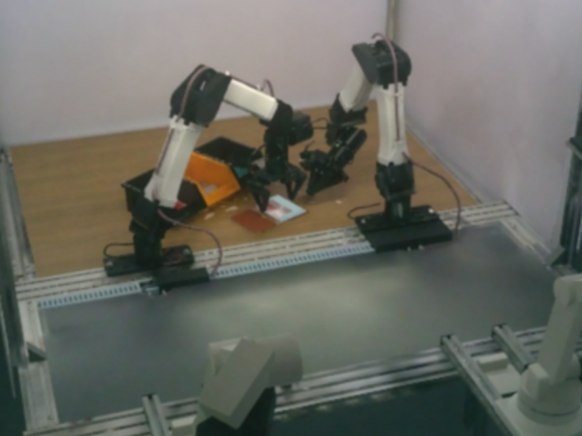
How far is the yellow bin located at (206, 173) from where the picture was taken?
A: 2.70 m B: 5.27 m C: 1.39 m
A
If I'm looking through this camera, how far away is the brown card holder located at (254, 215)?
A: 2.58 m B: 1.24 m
A
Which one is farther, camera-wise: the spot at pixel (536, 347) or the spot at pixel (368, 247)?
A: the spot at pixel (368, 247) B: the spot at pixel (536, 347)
A
